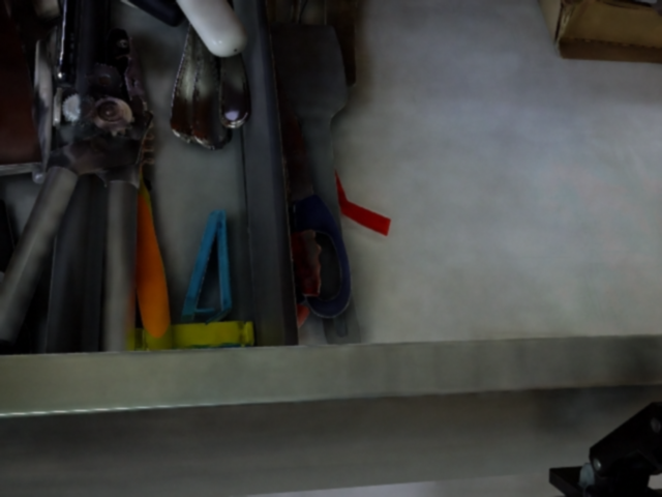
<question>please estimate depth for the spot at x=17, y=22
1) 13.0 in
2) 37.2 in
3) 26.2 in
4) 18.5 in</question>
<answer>4</answer>
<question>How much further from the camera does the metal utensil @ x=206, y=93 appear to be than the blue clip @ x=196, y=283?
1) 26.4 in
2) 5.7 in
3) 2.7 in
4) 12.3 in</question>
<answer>3</answer>
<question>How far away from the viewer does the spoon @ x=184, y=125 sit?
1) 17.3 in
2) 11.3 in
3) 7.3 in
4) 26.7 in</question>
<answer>1</answer>
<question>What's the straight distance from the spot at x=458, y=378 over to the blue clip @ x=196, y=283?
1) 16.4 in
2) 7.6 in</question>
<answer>2</answer>
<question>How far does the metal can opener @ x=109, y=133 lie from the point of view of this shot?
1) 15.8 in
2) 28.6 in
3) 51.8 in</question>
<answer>1</answer>
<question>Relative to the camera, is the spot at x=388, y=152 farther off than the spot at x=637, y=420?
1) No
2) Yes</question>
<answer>2</answer>
